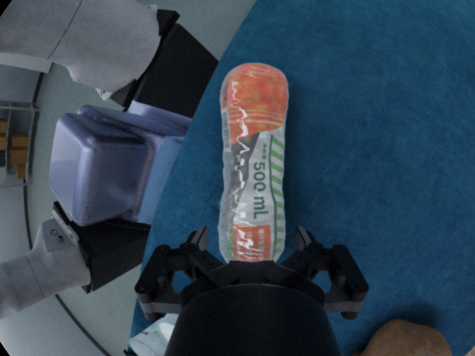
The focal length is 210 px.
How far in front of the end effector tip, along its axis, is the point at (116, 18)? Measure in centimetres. about 1.4 cm
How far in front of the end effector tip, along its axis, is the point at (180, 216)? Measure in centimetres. about 5.9 cm
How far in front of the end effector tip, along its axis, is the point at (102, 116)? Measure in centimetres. about 20.8 cm
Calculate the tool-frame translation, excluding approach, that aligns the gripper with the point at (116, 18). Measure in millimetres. 171 mm left, 260 mm up
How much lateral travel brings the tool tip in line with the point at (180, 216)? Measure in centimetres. 9.3 cm left
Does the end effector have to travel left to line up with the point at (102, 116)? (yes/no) yes
